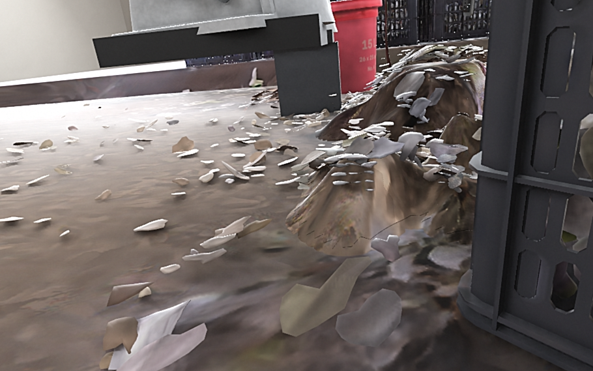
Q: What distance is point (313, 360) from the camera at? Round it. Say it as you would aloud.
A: Twenty-two centimetres.
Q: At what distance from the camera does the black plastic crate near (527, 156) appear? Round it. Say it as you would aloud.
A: Eighteen centimetres.
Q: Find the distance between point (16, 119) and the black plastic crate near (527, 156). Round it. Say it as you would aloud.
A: One hundred fifty-six centimetres.
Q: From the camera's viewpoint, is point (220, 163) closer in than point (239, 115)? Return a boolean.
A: True
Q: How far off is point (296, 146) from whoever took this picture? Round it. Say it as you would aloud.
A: Sixty-four centimetres.
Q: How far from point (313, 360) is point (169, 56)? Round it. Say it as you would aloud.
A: Twenty-eight centimetres.
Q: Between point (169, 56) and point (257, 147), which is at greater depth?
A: Point (257, 147).
